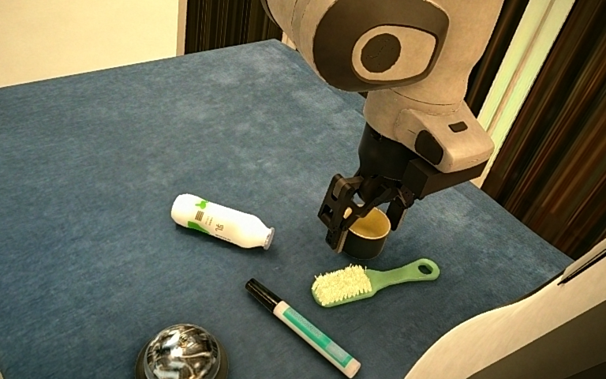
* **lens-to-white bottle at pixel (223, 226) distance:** 22.7 in
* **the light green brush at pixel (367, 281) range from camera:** 22.1 in
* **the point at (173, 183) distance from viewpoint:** 26.0 in
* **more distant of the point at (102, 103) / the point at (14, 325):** the point at (102, 103)
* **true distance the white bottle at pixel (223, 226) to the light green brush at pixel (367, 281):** 6.8 in
